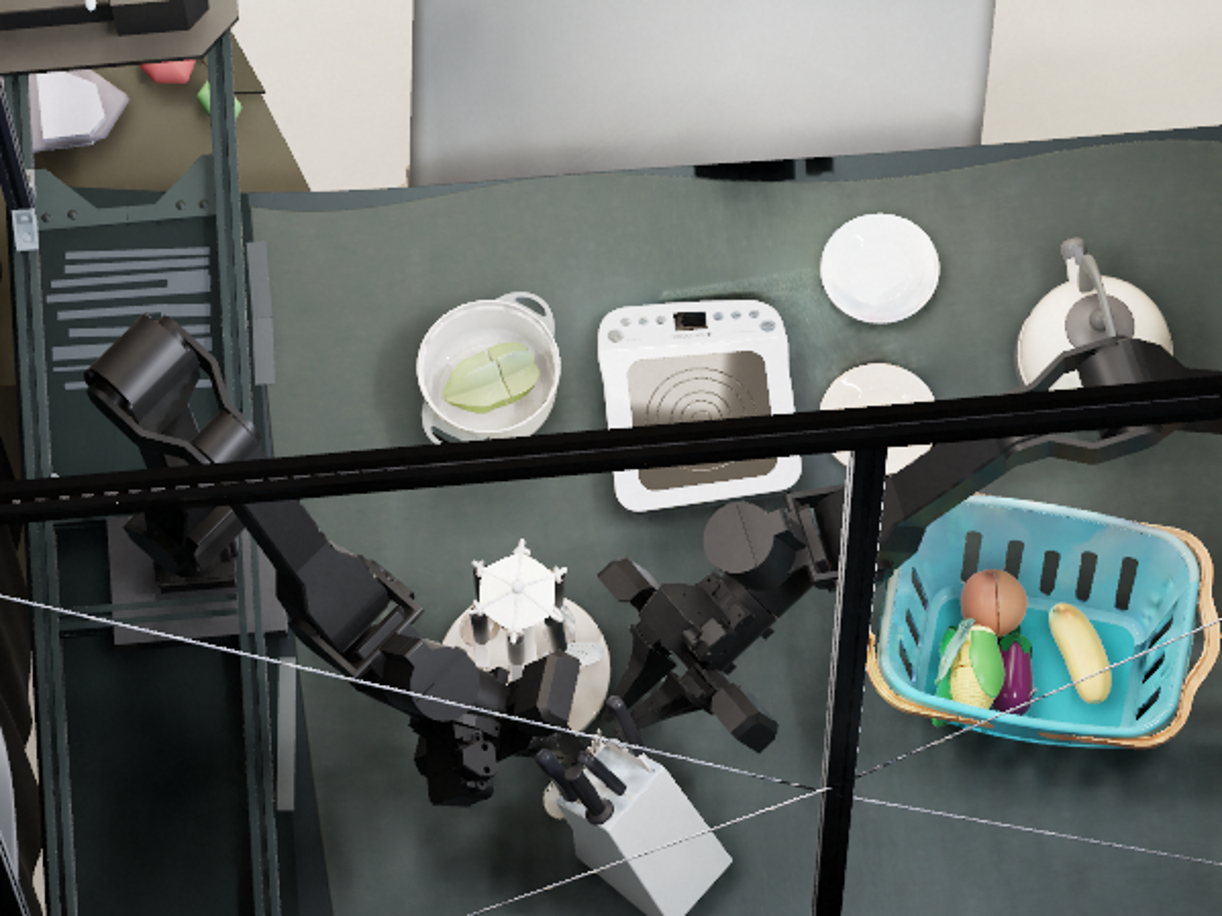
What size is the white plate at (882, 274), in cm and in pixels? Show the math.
Actual size ≈ 9.7 cm
Edges: (820, 269), (938, 269)
Size in the image = 938 - 820 = 118 px
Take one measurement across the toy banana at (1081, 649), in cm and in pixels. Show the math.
Actual size ≈ 8.5 cm
Edges: (1062, 604), (1103, 699)
Size in the image = √((1103 - 1062)² + (699 - 604)²) = 103 px
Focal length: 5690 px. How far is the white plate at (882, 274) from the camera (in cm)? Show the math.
Depth = focal length × actual size / size in the image = 5690 × 9.7 / 118 = 467.7 cm
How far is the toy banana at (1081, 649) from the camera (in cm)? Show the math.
Depth = focal length × actual size / size in the image = 5690 × 8.5 / 103 = 469.6 cm
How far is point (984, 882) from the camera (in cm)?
454.0
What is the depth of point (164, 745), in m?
4.61
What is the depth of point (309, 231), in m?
4.74
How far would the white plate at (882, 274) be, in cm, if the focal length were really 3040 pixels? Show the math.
Depth = focal length × actual size / size in the image = 3040 × 9.7 / 118 = 249.9 cm
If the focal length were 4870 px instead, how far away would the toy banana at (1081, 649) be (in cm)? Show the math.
Depth = focal length × actual size / size in the image = 4870 × 8.5 / 103 = 401.9 cm
